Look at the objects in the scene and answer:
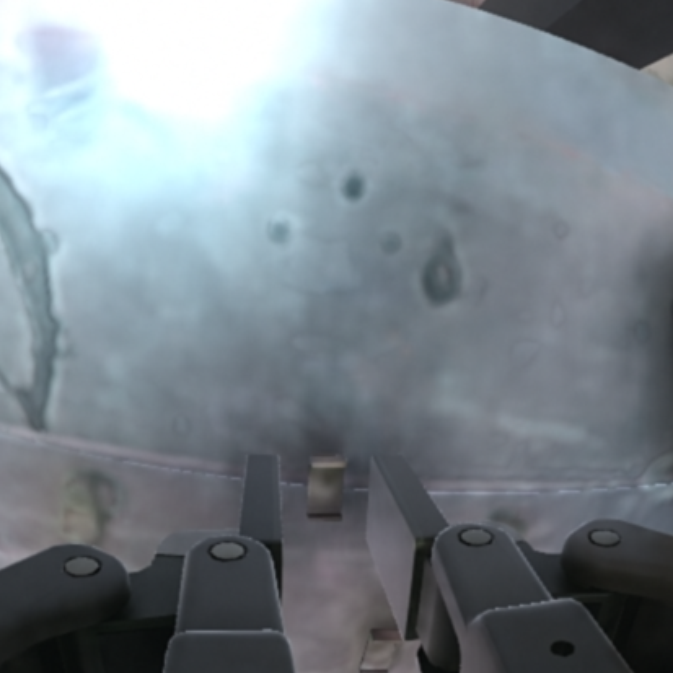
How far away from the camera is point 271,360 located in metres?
0.119

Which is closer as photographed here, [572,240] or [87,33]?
[87,33]

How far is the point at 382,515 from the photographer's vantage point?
0.103 m

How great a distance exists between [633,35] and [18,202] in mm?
543

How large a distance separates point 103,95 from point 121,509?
9.8cm

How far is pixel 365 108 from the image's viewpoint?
0.371 feet

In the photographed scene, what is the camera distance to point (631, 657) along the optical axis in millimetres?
67

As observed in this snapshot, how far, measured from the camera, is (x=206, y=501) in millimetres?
121

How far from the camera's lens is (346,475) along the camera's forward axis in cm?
12.5

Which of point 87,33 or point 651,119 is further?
point 651,119

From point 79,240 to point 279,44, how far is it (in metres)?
0.064

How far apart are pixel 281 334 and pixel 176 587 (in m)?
0.063

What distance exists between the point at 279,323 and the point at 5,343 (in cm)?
6.6

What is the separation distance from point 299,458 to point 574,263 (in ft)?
0.268

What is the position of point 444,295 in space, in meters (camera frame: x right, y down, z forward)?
(0.025, -0.009, 0.122)

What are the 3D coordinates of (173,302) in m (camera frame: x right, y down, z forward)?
(-0.036, -0.007, 0.114)

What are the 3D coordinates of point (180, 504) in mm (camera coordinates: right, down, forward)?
(-36, 41, 121)

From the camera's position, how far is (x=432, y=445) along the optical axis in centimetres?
12.7

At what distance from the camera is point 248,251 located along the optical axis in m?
0.115

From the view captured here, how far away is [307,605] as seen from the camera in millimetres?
129
